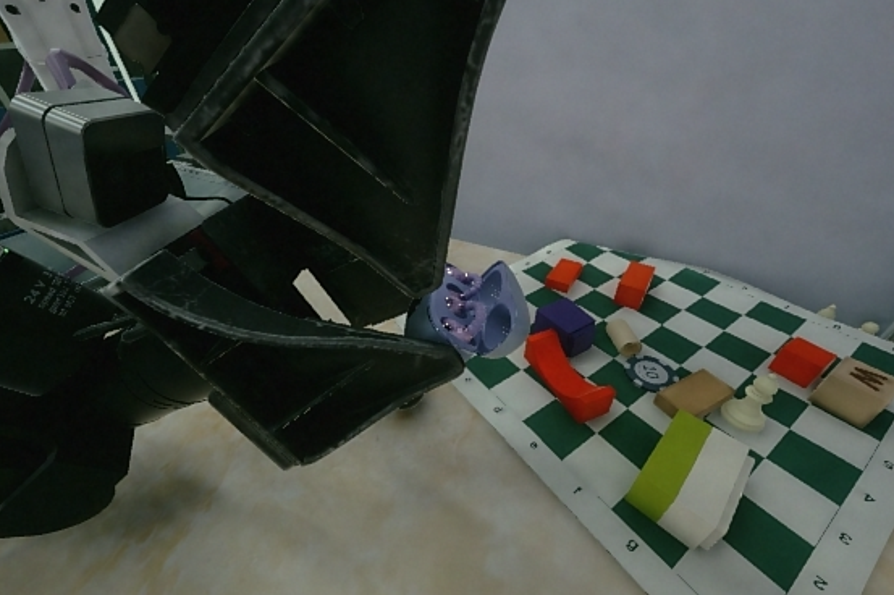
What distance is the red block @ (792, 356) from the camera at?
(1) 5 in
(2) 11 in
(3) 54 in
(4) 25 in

2

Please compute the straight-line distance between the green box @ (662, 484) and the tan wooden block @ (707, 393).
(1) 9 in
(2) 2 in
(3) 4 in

3

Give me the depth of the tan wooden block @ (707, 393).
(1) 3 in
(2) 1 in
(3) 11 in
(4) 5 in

3

